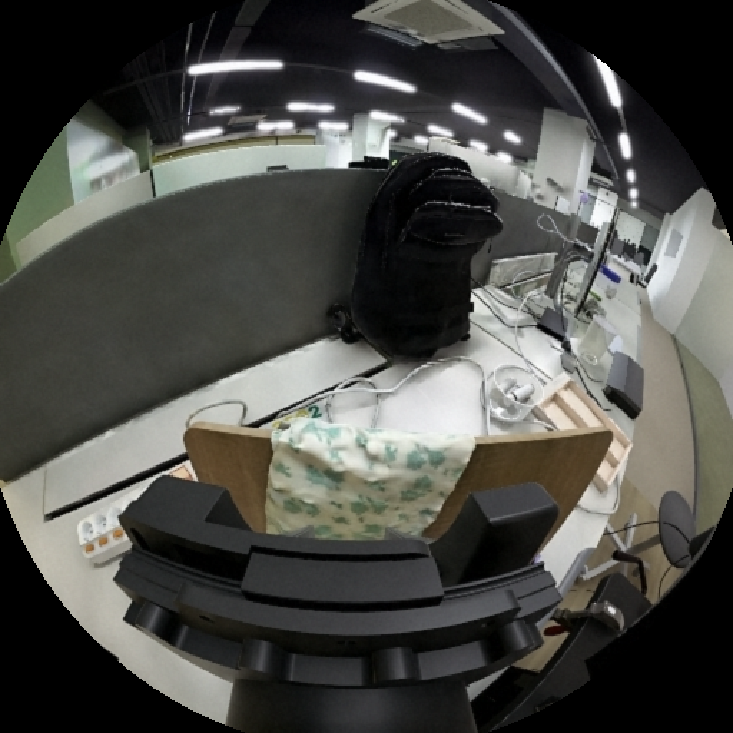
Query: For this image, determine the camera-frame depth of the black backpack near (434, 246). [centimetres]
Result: 48.5cm.
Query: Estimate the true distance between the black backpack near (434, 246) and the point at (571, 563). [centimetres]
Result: 65.1cm.
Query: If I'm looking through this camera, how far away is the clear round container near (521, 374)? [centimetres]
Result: 52.0cm.
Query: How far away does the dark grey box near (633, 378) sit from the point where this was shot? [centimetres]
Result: 54.8cm.
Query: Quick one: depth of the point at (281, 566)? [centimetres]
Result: 3.1cm.
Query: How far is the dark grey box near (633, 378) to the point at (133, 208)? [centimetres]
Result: 129.1cm.
